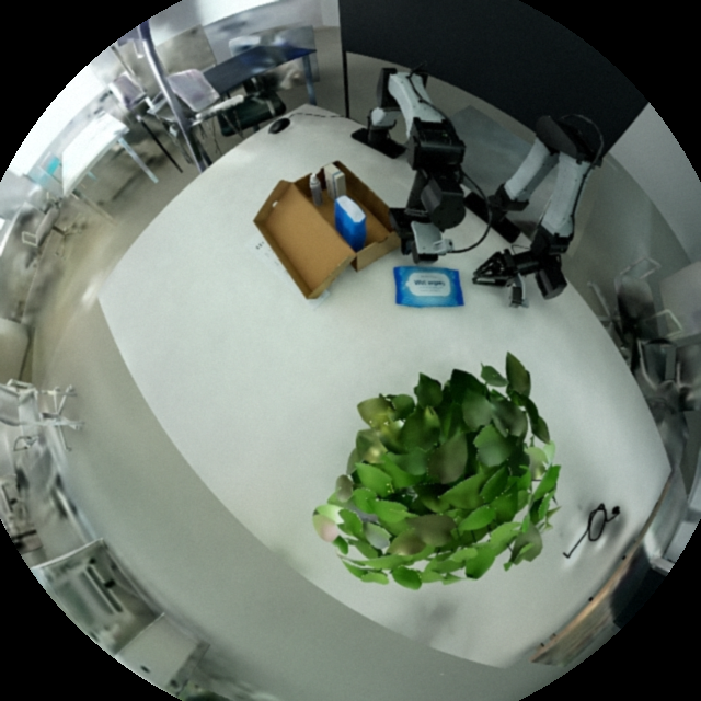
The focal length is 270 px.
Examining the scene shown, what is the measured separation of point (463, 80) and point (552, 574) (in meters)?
2.115

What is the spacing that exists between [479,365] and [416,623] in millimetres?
803

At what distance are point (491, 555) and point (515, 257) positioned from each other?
24.01 inches

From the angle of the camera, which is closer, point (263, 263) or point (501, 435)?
point (501, 435)

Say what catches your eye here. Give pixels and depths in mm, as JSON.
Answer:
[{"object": "green plant", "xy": [427, 455], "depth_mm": 344}, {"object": "blue wet wipes pack", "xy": [447, 286], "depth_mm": 623}, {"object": "white medicine carton", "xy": [331, 174], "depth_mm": 578}]

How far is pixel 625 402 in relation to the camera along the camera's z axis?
22.07 inches

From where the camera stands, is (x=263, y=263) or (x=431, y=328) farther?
(x=263, y=263)

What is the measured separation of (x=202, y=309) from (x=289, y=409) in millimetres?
370

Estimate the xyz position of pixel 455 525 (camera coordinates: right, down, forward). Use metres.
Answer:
(0.146, 0.244, 0.299)

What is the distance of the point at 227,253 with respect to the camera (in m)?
0.680

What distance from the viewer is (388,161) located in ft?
2.354

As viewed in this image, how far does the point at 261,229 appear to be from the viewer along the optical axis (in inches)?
25.77

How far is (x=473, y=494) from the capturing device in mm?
308

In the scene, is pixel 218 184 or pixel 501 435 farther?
pixel 218 184

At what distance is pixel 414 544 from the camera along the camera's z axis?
30.7 cm

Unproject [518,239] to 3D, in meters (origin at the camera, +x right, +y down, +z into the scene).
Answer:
(0.515, -0.341, 0.659)

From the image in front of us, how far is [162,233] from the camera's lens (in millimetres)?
711

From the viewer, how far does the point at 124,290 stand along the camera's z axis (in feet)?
2.246
